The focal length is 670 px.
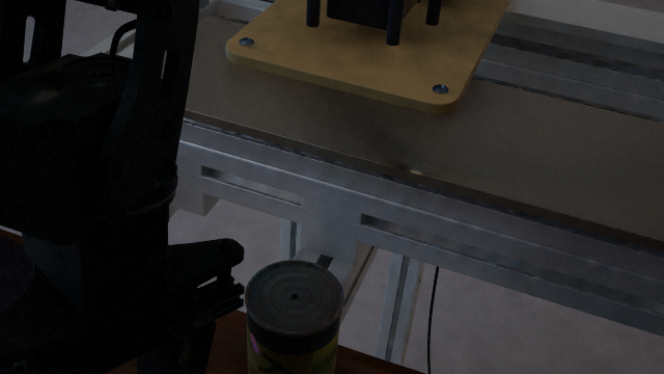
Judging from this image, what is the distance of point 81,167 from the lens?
0.16m

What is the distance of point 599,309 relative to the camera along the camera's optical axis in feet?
1.19

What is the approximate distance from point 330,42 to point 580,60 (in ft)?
0.68

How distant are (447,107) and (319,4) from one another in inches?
3.84

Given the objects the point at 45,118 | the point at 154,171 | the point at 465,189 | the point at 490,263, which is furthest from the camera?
the point at 490,263

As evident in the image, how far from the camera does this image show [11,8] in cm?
16.8

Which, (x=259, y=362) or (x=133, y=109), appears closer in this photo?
(x=133, y=109)

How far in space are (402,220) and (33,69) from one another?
0.792ft

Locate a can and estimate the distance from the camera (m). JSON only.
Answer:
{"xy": [286, 313], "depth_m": 0.281}

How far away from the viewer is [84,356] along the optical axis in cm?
20.4

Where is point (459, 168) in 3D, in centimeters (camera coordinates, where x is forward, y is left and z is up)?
(33.0, -6.2, 0.9)

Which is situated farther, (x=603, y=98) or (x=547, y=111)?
(x=603, y=98)

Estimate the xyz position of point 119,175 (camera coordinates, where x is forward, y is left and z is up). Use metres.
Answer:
(0.157, 0.050, 0.003)

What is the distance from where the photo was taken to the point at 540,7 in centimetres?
49.0

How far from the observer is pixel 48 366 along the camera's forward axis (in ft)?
0.66

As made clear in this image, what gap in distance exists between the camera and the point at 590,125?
370 millimetres

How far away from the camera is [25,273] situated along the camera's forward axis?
355 millimetres

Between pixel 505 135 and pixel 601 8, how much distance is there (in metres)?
0.20
